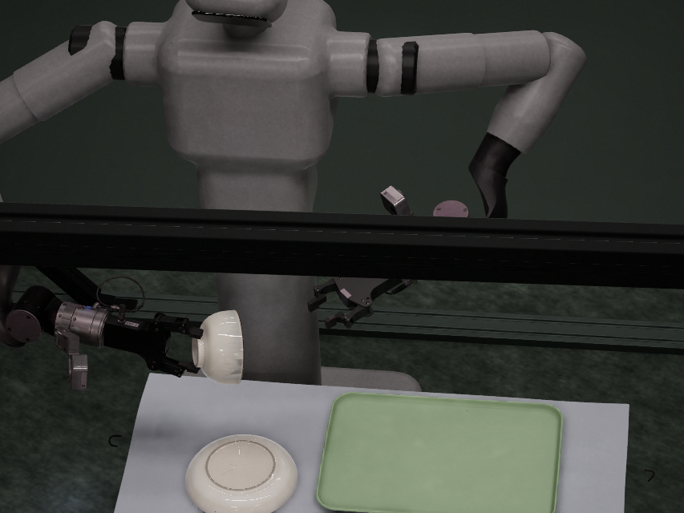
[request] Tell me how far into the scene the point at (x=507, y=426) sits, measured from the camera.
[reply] 3.6 m
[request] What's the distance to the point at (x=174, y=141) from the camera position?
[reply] 3.4 m
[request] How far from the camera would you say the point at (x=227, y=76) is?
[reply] 3.3 m
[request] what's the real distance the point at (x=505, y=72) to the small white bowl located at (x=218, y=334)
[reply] 0.6 m
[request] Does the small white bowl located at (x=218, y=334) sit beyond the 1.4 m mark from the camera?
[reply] yes
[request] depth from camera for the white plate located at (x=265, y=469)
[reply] 3.5 m
